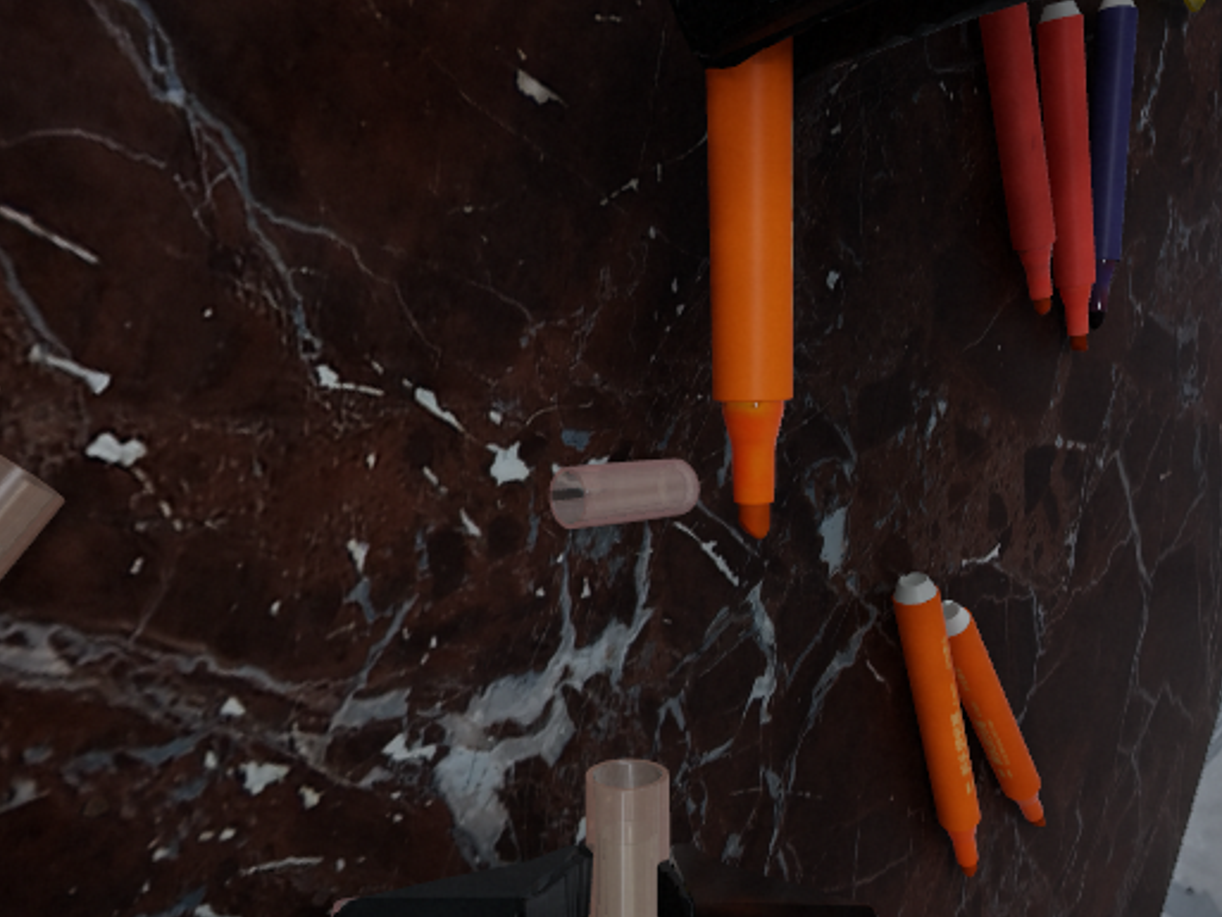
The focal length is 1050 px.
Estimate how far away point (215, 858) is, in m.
0.199
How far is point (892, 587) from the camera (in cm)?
34.9
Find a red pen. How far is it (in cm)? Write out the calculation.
Position in the image: (1075, 215)
Edge pixels: (1058, 2), (1077, 350)
Size in pixels = √((1077 − 1058)² + (350 − 2)²) = 349 px
Real size ≈ 12.3 cm
Distance = focal length × real size / size in pixels = 1050 × 12.3 / 349 = 37.0 cm
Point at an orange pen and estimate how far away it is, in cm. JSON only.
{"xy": [946, 727], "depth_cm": 35.5}
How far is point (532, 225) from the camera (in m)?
0.235
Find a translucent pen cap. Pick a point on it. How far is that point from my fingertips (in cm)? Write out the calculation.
Where the fingertips would meet: at (629, 884), depth ≈ 18.9 cm
Translucent pen cap: at (599, 491), depth ≈ 23.8 cm
Forward = object depth − fingertip depth = 23.8 − 18.9 = 4.9 cm
Right of the fingertips ≈ -0.9 cm
Down from the fingertips ≈ -7.2 cm
Total distance = √(forward² + right² + down²) = √(4.9² + (-0.9)² + (-7.2)²) = 8.8 cm
